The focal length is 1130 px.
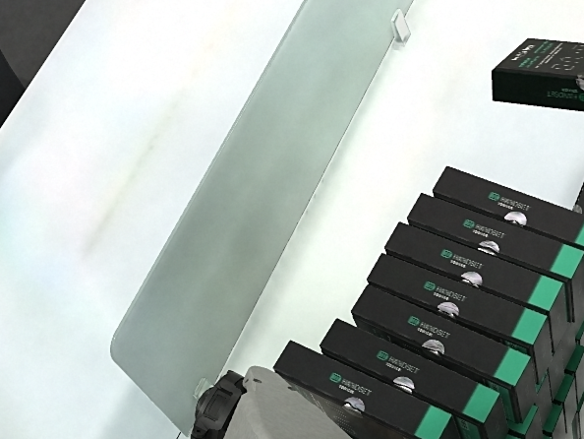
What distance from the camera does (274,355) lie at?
5.591ft

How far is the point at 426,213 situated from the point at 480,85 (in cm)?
66.4

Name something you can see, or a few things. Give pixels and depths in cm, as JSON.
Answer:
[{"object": "frosted glass divider", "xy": [203, 302], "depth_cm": 159.1}]

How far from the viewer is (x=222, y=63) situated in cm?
203.1

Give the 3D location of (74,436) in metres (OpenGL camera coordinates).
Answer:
(-0.326, -0.326, -1.718)

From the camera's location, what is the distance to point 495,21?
76.03 inches

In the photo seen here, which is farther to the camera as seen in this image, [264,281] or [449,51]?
[449,51]

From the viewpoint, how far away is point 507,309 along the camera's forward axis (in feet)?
3.86

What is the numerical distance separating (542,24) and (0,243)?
0.98 m

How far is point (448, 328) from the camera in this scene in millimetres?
1182

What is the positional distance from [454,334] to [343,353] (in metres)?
0.12

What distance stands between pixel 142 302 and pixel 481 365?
489mm

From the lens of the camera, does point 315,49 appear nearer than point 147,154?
Yes

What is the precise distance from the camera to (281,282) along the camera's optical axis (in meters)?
1.77

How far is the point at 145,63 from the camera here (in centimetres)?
207.6

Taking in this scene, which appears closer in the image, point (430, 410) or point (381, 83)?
point (430, 410)

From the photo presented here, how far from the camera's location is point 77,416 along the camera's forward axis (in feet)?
5.69

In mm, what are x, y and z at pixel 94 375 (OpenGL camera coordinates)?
(-303, -240, -1765)
